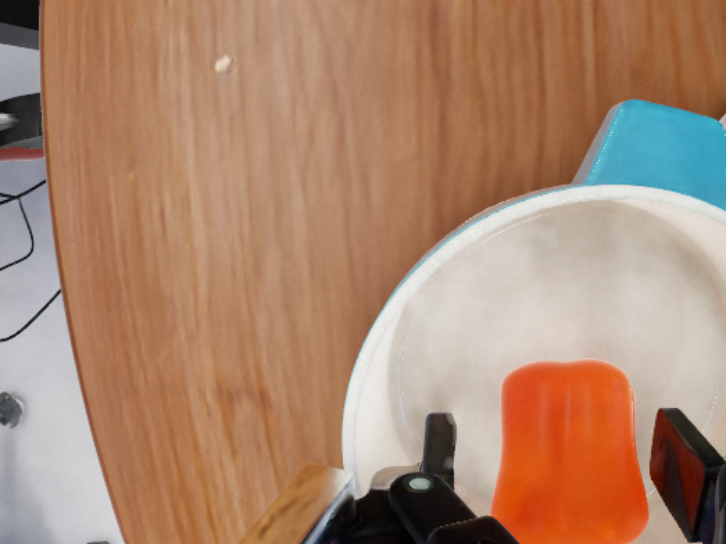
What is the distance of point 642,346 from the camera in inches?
6.90

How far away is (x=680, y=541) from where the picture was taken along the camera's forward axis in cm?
15.6

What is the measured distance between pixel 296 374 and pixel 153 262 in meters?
0.06

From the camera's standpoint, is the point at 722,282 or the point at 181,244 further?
the point at 181,244

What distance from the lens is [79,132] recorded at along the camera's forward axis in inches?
7.77

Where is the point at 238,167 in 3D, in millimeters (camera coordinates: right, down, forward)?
(-40, -34, 190)

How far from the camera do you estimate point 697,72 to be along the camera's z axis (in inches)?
6.34

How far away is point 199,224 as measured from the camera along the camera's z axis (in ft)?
0.64

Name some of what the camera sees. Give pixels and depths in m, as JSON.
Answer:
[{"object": "orange-red toy pepper", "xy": [567, 450], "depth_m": 0.144}]

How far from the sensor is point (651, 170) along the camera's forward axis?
0.12 meters

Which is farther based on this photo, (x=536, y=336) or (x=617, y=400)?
(x=536, y=336)

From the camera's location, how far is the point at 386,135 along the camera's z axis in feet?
0.59

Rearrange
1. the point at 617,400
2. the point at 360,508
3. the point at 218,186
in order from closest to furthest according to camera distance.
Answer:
1. the point at 360,508
2. the point at 617,400
3. the point at 218,186

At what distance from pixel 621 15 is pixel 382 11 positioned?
7.3 cm

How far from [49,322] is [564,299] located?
111.5 centimetres

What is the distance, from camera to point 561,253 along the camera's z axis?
0.574ft

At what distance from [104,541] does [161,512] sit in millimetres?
1121

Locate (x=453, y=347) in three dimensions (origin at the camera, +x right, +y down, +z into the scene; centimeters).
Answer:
(2.8, 2.3, 18.6)
